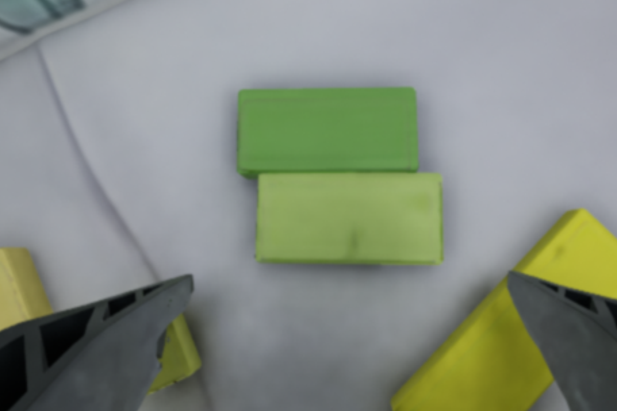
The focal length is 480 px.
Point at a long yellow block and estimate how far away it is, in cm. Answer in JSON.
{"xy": [491, 367], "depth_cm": 15.0}
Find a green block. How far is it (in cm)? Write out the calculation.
Location: (333, 141)
Endpoints: (236, 134), (418, 129)
Span in the image = √((418 - 236)² + (134 - 129)²) = 182 px
Real span ≈ 6.0 cm
Distance = focal length · real span / span in the image = 480 · 6.0 / 182 = 15.8 cm
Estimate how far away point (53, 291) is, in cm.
16.4
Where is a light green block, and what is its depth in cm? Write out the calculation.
Location: (325, 215)
Endpoints: (257, 218), (442, 218)
Span in the image = 442 - 257 = 185 px
Real span ≈ 6.0 cm
Distance = focal length · real span / span in the image = 480 · 6.0 / 185 = 15.6 cm
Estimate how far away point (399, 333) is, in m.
0.16
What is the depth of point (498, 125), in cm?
17.5
